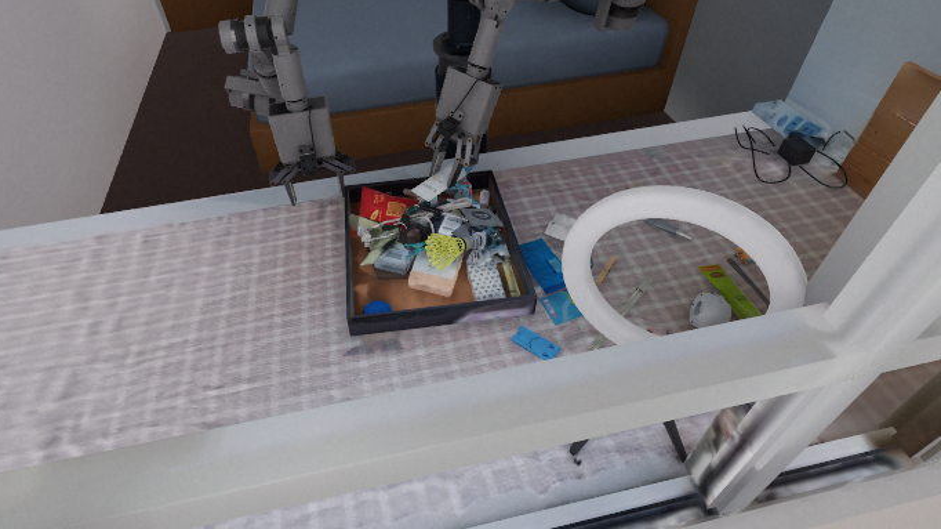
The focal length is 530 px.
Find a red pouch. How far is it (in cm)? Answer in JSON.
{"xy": [370, 209], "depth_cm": 107.5}
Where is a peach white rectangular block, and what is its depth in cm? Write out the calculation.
Pixel: (420, 276)
Edges: (414, 264), (457, 274)
Size in pixels = sqrt((457 - 414)^2 + (274 - 264)^2) = 44 px
Actual size ≈ 8.2 cm
Depth = focal length * actual size / size in pixels = 530 * 8.2 / 44 = 98.8 cm
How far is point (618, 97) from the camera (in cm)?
257.4
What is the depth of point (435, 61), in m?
2.30
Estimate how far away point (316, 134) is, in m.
0.88
